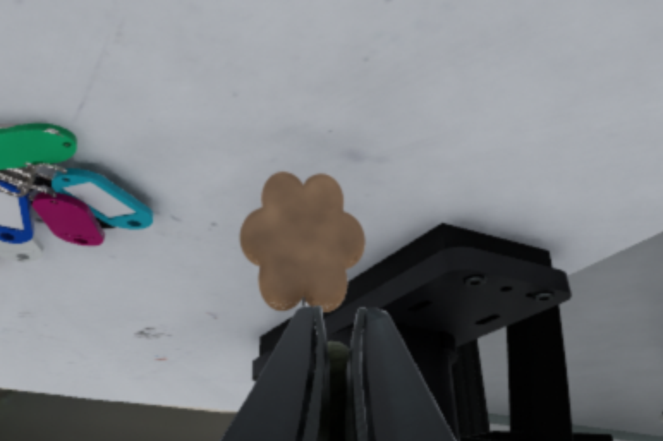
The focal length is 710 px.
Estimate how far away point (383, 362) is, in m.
0.08
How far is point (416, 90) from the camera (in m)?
0.23
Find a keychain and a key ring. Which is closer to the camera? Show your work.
Keychain: at (315, 232), depth ≈ 21.5 cm
Key ring: at (66, 196), depth ≈ 26.8 cm
Comparison: 21.5 < 26.8
Answer: keychain
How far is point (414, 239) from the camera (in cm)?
32.0
